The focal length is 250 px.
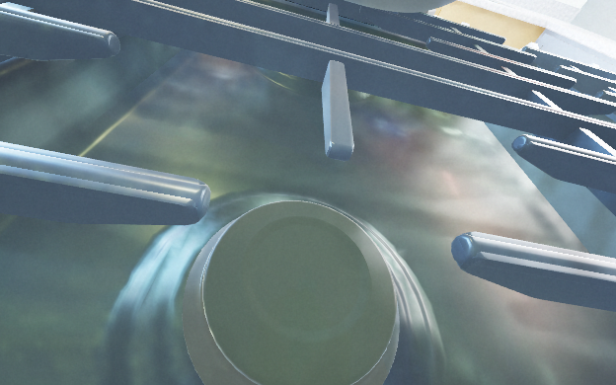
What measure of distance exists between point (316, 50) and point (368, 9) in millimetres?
153

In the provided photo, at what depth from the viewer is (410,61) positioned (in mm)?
161

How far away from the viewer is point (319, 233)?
81 millimetres

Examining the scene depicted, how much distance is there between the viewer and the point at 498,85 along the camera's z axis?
169 mm

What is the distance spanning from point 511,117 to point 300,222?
13.3 cm

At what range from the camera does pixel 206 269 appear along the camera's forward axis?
67 mm

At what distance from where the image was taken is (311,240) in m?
0.079

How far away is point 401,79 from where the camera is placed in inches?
4.87

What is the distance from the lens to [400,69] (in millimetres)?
122

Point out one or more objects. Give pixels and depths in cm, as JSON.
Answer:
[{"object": "burner cap", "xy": [262, 311], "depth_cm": 6.1}]

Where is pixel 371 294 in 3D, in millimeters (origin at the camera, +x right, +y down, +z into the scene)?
(18, 29, 70)

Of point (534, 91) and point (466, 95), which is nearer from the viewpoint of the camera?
point (466, 95)

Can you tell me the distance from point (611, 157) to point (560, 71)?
0.216 metres

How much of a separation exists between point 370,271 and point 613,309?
0.202ft

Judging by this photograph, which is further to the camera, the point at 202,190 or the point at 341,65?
the point at 341,65

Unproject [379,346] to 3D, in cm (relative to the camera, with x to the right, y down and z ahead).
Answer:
(1.8, 3.9, 6.3)

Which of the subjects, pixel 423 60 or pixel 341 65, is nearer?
pixel 341 65

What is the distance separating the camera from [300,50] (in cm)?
11.7
